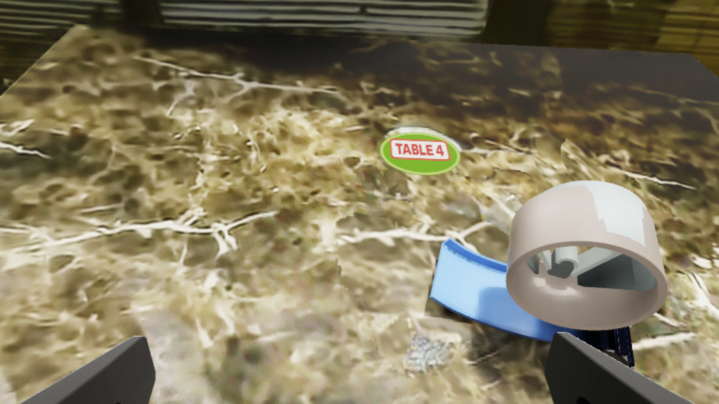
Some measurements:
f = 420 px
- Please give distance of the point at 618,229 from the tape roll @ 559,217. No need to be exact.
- 1 inch
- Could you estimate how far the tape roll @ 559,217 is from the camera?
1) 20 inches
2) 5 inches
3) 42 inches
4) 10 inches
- 4
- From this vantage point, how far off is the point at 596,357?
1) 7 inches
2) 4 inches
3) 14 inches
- 2
